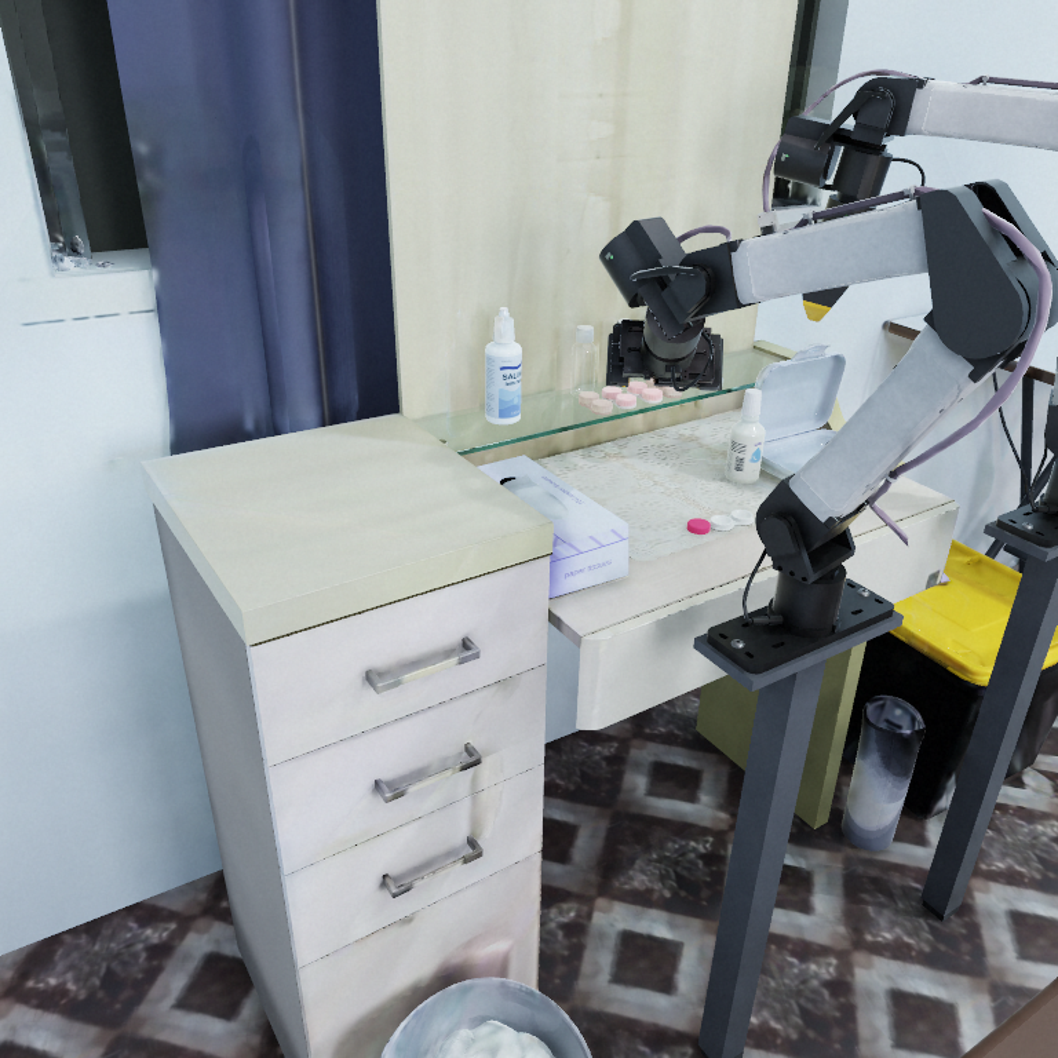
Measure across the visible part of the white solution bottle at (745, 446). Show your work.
Physical span ≈ 9.0 cm
Endpoints: (741, 483), (749, 416)
Span in pixels = √((749 - 741)² + (483 - 416)²) = 67 px
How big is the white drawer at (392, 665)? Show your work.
Physical span ≈ 30.5 cm
Endpoints: (255, 706), (548, 619)
Span in pixels = √((548 - 255)² + (706 - 619)²) = 306 px
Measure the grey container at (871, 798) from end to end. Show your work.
Physical span ≈ 26.7 cm
Endpoints: (869, 851), (898, 698)
Span in pixels = √((898 - 869)² + (851 - 698)²) = 156 px
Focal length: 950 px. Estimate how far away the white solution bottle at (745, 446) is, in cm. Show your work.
Depth = focal length × physical span / span in pixels = 950 × 9.0 / 67 = 127.6 cm
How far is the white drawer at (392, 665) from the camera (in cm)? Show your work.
Depth = focal length × physical span / span in pixels = 950 × 30.5 / 306 = 94.7 cm
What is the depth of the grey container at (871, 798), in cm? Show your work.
Depth = focal length × physical span / span in pixels = 950 × 26.7 / 156 = 162.6 cm
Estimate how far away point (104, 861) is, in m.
1.404
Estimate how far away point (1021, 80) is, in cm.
100.2
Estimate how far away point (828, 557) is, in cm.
89.2
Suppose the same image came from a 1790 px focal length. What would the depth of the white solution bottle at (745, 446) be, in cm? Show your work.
Depth = focal length × physical span / span in pixels = 1790 × 9.0 / 67 = 240.4 cm
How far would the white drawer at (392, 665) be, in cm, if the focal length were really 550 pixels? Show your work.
Depth = focal length × physical span / span in pixels = 550 × 30.5 / 306 = 54.8 cm
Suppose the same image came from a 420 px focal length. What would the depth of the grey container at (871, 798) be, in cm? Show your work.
Depth = focal length × physical span / span in pixels = 420 × 26.7 / 156 = 71.9 cm
